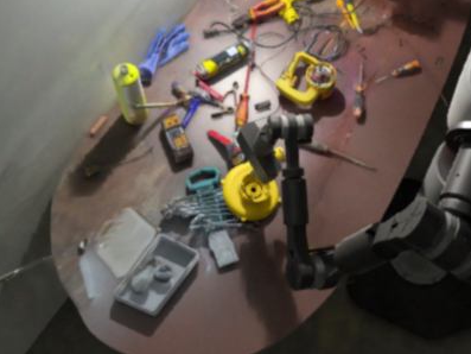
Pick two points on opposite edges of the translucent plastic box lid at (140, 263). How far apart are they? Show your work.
Actual size ≈ 26.5 cm
Edge pixels: (98, 232), (175, 288)
Apparent size = √((175 − 98)² + (288 − 232)²) = 95 px
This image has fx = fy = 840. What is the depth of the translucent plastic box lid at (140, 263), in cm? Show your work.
Distance = focal length × actual size / apparent size = 840 × 26.5 / 95 = 234.3 cm
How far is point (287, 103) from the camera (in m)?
2.448
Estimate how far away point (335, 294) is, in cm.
291.1
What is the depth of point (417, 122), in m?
2.395
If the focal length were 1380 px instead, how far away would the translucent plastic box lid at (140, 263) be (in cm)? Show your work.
Distance = focal length × actual size / apparent size = 1380 × 26.5 / 95 = 384.9 cm
